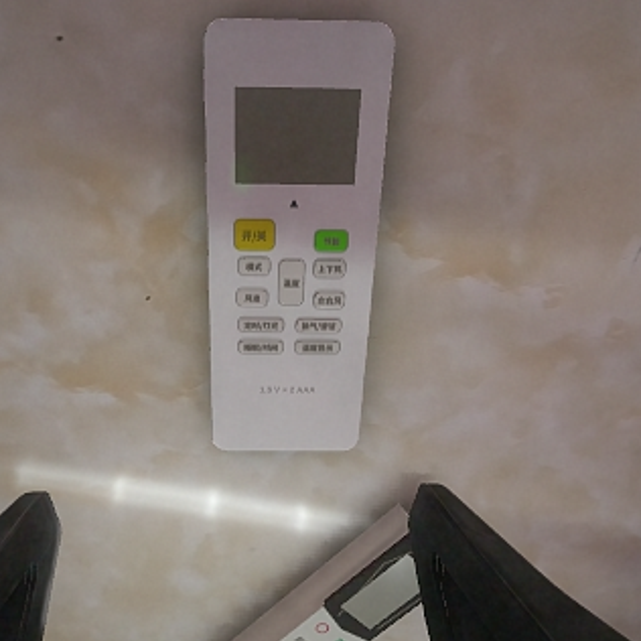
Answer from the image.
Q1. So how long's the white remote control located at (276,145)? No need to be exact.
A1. 5 inches

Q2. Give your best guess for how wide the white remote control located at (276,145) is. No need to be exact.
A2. 2 inches

